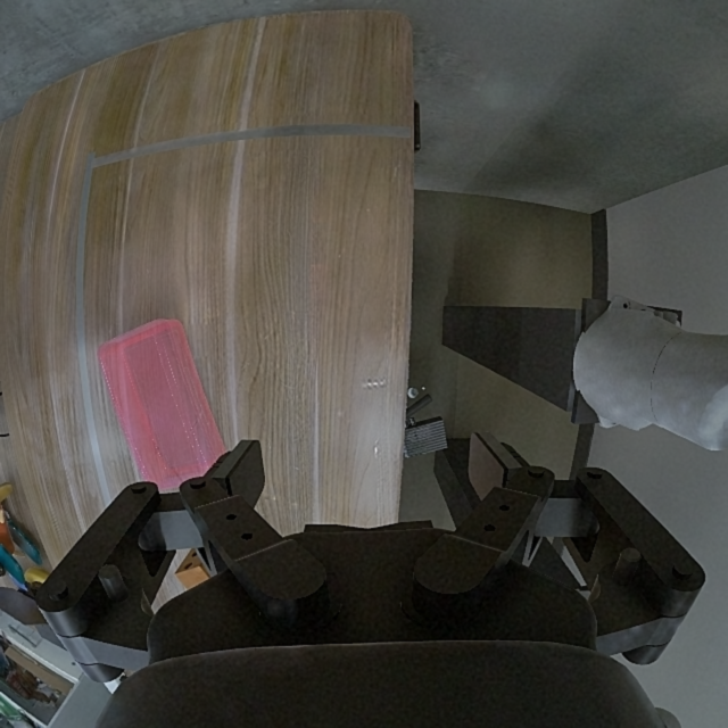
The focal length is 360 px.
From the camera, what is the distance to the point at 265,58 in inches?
14.48

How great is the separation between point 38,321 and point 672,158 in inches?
55.93

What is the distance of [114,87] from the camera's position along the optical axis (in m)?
0.366

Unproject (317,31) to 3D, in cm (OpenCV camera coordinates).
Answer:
(-6.5, -46.9, 36.0)

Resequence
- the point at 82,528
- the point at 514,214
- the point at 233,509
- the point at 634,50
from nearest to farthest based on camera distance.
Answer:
the point at 233,509
the point at 634,50
the point at 82,528
the point at 514,214

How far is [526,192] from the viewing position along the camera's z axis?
1118 millimetres

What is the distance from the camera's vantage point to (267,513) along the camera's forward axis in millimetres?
468

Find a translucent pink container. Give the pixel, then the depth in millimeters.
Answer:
[148,414], 387 millimeters

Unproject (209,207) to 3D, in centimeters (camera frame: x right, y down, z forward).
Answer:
(-19.5, -19.8, 40.4)

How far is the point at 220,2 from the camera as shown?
307mm

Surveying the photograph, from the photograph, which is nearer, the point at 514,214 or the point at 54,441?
the point at 54,441

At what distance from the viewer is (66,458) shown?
46.3 cm

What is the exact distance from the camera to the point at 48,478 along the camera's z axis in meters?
0.471

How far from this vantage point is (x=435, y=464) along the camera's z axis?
135.5 centimetres

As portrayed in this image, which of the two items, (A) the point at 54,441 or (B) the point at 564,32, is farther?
(A) the point at 54,441

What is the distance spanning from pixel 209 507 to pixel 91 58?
0.756 metres

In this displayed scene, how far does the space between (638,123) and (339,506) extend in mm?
957

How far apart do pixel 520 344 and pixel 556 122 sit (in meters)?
0.531
